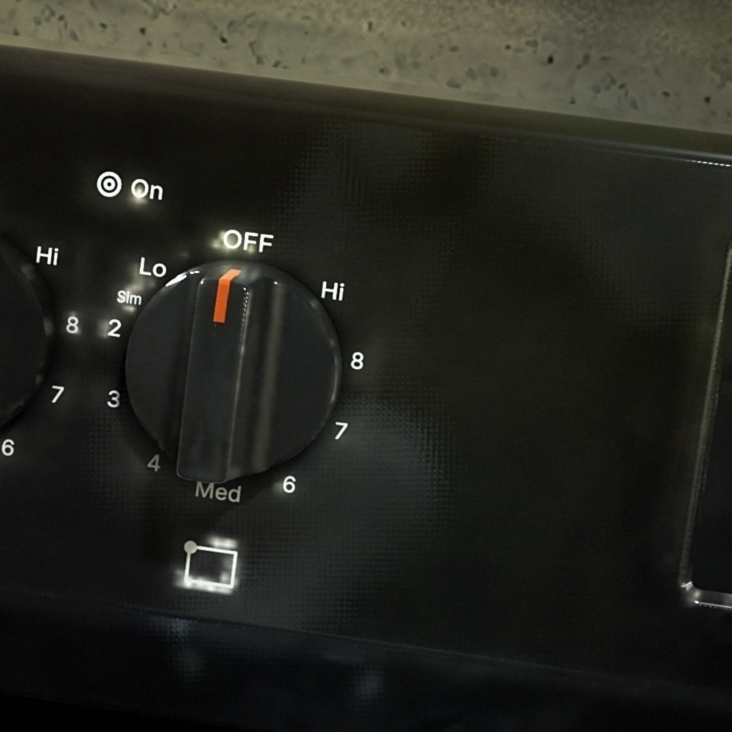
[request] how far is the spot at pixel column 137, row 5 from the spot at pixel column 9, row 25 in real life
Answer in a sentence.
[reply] It comes to 41 mm.
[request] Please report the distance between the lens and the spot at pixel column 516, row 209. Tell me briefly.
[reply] Depth: 467 mm.
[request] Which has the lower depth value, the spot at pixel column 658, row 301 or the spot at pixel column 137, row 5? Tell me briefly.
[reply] Going with the spot at pixel column 658, row 301.
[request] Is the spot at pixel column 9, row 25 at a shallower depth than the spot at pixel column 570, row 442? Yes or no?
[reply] no
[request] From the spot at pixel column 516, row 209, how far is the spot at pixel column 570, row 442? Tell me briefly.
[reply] Close to 59 mm.
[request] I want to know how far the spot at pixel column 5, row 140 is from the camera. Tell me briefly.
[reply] 476 mm from the camera.
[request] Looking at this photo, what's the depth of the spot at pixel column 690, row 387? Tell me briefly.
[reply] 467 mm, roughly.
